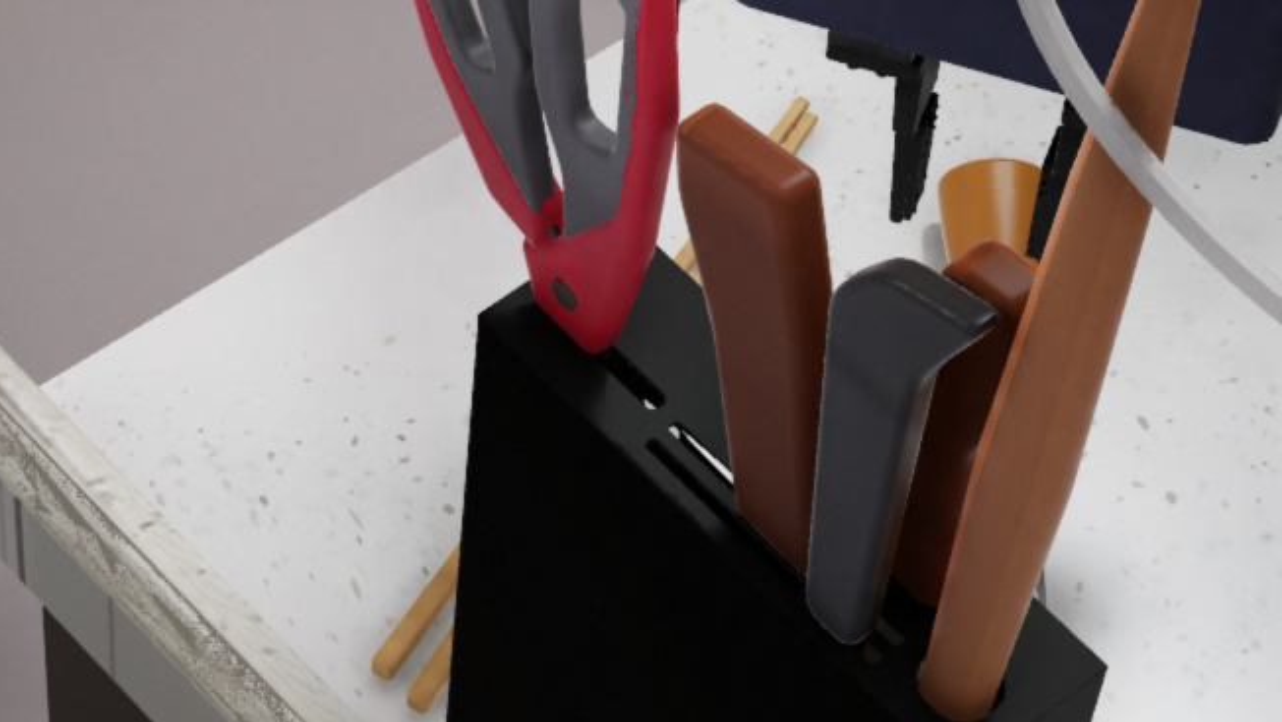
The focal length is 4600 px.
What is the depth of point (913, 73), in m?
1.220
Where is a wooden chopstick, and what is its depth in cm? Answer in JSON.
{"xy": [396, 656], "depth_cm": 126.8}
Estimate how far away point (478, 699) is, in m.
1.112
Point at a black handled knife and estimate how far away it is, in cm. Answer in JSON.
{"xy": [858, 484], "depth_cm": 90.8}
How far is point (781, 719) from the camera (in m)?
0.987
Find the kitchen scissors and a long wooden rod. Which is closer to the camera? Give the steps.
Kitchen scissors: at (588, 298), depth ≈ 97.4 cm
Long wooden rod: at (1047, 418), depth ≈ 85.7 cm
Compare the depths: 85.7 < 97.4
Answer: long wooden rod
